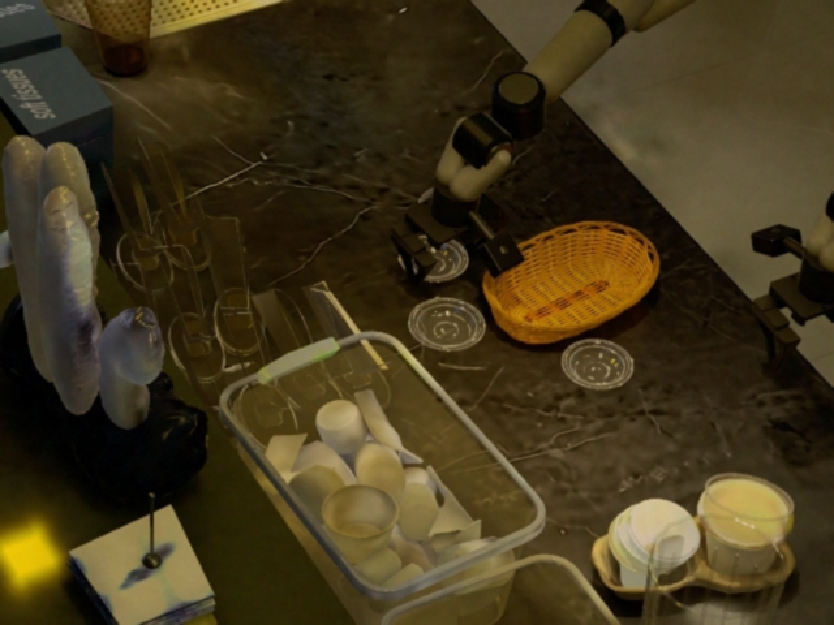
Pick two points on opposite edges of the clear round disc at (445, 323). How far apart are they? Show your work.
Real size ≈ 9.2 cm
Edge pixels: (407, 321), (484, 327)
Size in the image = √((484 − 407)² + (327 − 321)²) = 77 px
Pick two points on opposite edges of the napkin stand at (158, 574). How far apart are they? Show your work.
Real size ≈ 11.0 cm
Edge pixels: (101, 615), (192, 551)
Size in the image = √((192 − 101)² + (615 − 551)²) = 111 px
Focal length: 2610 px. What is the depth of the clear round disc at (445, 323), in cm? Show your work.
Distance = focal length × real size ÷ size in the image = 2610 × 9.2 ÷ 77 = 311.8 cm
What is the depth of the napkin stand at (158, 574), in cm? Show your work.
Distance = focal length × real size ÷ size in the image = 2610 × 11.0 ÷ 111 = 258.6 cm
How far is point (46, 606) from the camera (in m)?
2.54
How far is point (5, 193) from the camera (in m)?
2.58
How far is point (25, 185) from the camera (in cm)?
255.1
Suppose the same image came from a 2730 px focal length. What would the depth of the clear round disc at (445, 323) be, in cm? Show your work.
Distance = focal length × real size ÷ size in the image = 2730 × 9.2 ÷ 77 = 326.2 cm
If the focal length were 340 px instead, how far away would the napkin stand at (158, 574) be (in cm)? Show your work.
Distance = focal length × real size ÷ size in the image = 340 × 11.0 ÷ 111 = 33.7 cm
